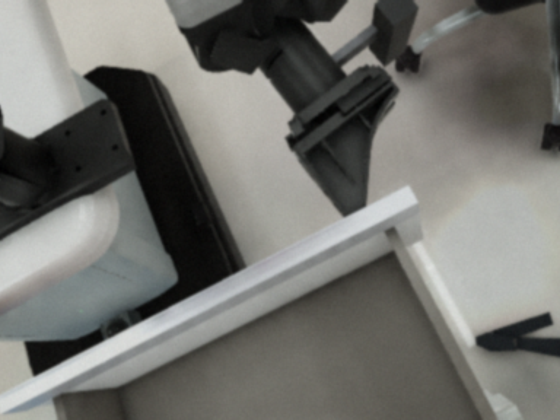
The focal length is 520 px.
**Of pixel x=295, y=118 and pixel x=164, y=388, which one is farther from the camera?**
Pixel x=164, y=388 is farther.

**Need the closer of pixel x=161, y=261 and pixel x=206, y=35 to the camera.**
Pixel x=206, y=35 is closest.

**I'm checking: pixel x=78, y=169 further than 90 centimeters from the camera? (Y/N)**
N

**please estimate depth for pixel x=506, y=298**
Roughly 104.6 centimeters.

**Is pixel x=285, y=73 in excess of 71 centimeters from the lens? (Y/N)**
N

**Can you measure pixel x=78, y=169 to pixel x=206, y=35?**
It comes to 18.2 centimeters.

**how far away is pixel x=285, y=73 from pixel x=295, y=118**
Approximately 5.0 centimeters.

